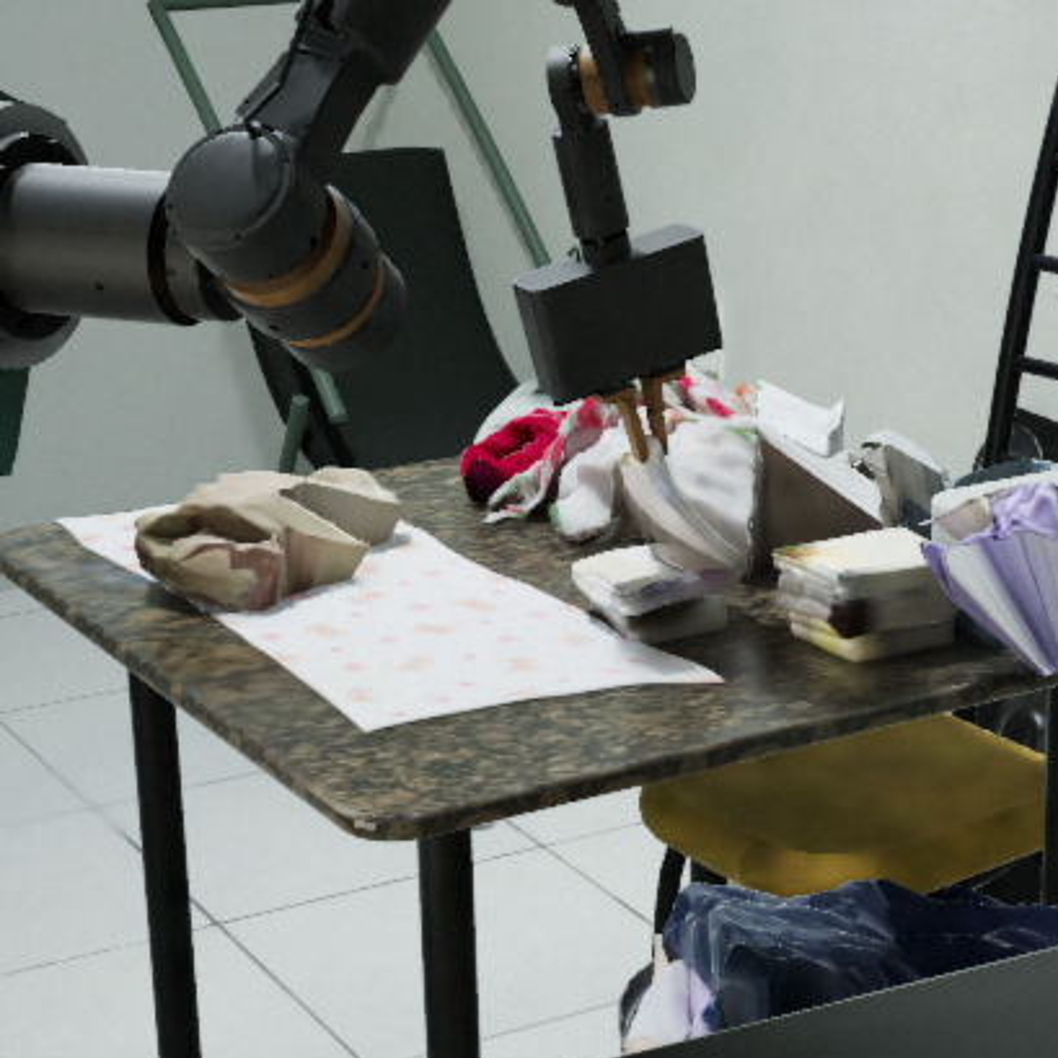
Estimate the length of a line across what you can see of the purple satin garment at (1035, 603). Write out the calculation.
Actual span ≈ 14.2 cm
Edges: (1021, 483), (1044, 674)
Apparent span = √((1044 − 1021)² + (674 − 483)²) = 192 px
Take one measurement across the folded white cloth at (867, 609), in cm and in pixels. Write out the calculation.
Actual span ≈ 13.1 cm
Edges: (776, 602), (949, 616)
Apparent span = √((949 − 776)² + (616 − 602)²) = 174 px
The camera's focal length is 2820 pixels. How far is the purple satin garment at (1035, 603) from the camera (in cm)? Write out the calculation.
Distance = focal length × actual span ÷ apparent span = 2820 × 14.2 ÷ 192 = 208.6 cm
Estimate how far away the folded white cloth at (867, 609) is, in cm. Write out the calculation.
Distance = focal length × actual span ÷ apparent span = 2820 × 13.1 ÷ 174 = 212.3 cm
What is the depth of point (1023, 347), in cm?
267.3
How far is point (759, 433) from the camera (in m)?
2.303
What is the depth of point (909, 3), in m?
3.394
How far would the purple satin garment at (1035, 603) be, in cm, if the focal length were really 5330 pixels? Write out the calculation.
Distance = focal length × actual span ÷ apparent span = 5330 × 14.2 ÷ 192 = 394.2 cm
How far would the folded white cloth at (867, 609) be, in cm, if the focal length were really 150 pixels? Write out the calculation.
Distance = focal length × actual span ÷ apparent span = 150 × 13.1 ÷ 174 = 11.3 cm
